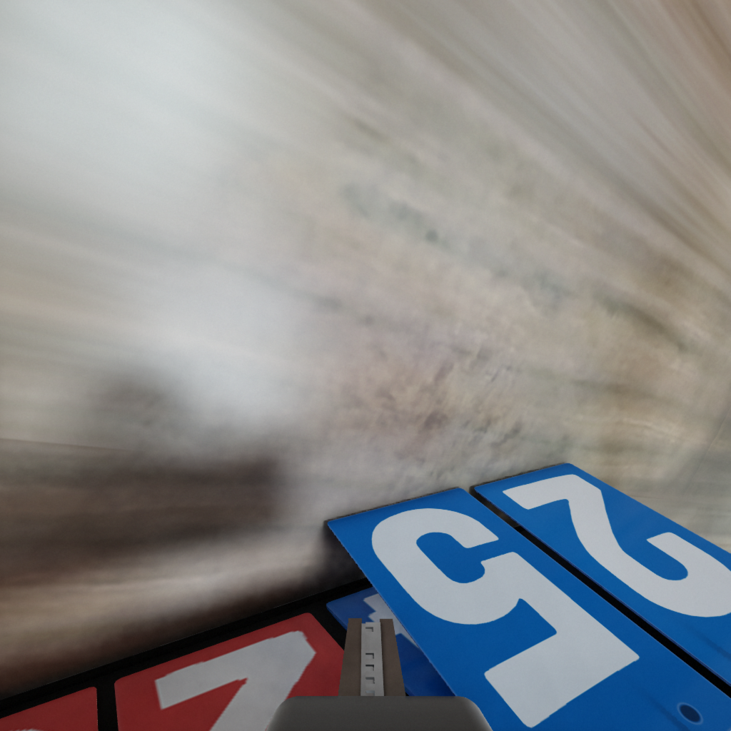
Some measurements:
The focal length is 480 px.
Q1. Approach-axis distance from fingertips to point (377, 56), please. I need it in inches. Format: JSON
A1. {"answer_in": 1.8}

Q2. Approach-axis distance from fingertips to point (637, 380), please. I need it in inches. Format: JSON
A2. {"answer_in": 7.5}

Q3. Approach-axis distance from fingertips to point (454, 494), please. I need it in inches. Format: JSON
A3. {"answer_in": 4.8}

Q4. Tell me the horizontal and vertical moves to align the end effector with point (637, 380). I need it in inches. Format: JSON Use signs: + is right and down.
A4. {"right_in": 7.0, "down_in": -1.8}

